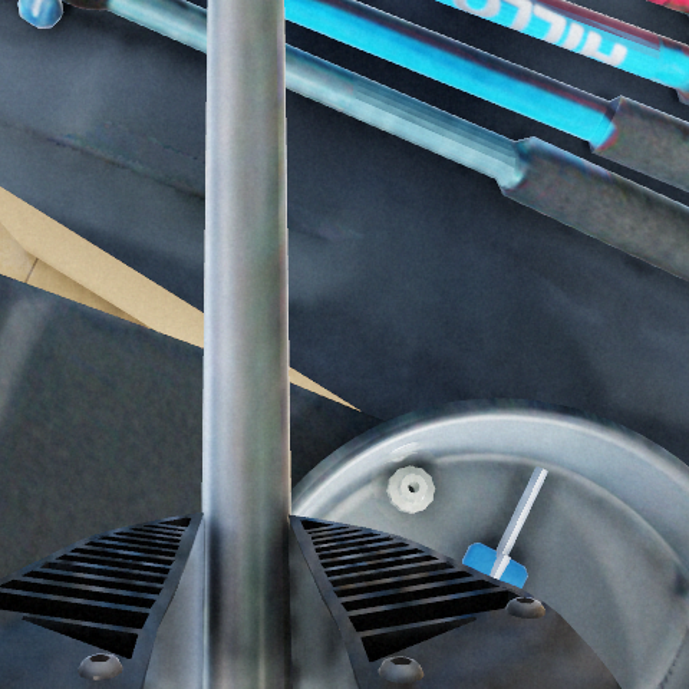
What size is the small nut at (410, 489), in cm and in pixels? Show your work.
Real size ≈ 1.4 cm
Endpoints: (394, 473), (427, 506)
Size in the image = √((427 − 394)² + (506 − 473)²) = 47 px
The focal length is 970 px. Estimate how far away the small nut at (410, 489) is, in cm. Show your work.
Distance from the camera = focal length × real size / size in the image = 970 × 1.4 / 47 = 28.9 cm
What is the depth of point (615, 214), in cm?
40.5
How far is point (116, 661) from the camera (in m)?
0.09
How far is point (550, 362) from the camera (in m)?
0.42
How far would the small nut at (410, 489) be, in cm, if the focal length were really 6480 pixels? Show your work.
Distance from the camera = focal length × real size / size in the image = 6480 × 1.4 / 47 = 193.0 cm
